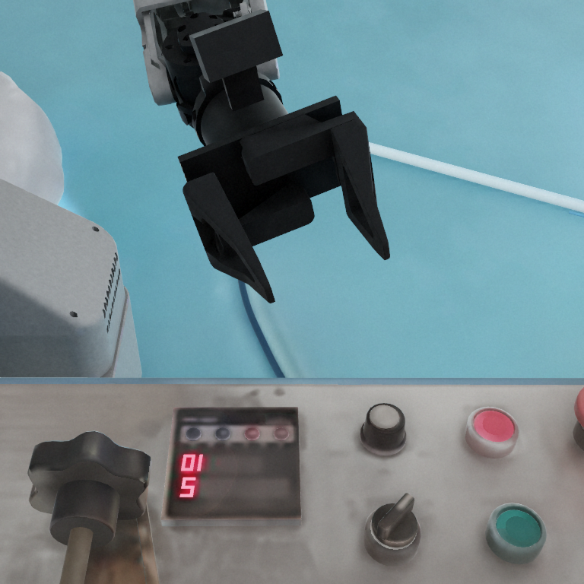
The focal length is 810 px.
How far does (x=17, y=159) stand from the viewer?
5.178 ft

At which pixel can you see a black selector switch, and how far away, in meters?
(395, 518), 0.406 meters

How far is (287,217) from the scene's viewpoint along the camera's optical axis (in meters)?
0.50

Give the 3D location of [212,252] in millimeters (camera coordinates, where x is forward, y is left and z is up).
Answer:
(485, 48, 24)

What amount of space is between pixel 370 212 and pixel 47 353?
76.8 cm

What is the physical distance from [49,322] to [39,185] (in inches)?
25.02

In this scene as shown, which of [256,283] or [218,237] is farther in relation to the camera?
[218,237]

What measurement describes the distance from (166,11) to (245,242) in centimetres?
31.3

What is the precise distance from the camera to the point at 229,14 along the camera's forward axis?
0.57 metres

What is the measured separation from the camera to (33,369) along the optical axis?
1.12m

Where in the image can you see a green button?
(518, 532)

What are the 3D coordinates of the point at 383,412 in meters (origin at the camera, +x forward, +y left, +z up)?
(0.465, -0.053, -0.070)

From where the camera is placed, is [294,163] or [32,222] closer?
[294,163]

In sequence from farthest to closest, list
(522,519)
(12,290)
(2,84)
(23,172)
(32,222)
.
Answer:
(2,84) > (23,172) > (32,222) > (12,290) > (522,519)

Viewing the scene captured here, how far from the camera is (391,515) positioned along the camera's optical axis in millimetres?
407

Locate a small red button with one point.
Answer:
(490, 426)

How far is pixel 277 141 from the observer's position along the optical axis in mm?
468

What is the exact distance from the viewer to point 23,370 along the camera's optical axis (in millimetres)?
1123

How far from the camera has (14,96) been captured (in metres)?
1.70

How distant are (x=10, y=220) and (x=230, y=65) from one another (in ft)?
2.55

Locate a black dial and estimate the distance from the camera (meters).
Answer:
[374,436], 0.461 meters
